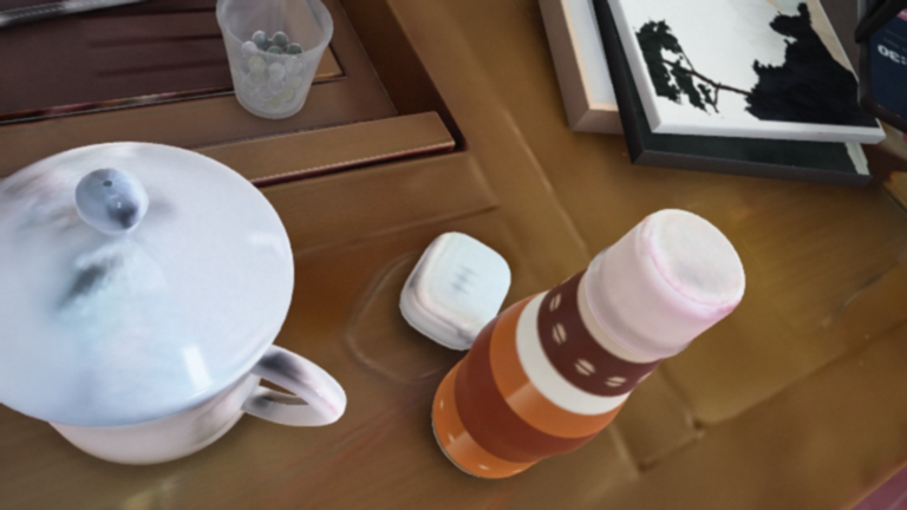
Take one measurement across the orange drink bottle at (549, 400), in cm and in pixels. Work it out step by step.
Real size ≈ 5.5 cm
Edges: (485, 324), (585, 443)
Size in pixels = √((585 − 485)² + (443 − 324)²) = 155 px
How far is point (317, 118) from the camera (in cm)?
41.5
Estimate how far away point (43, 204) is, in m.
0.171
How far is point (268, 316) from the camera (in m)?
0.189
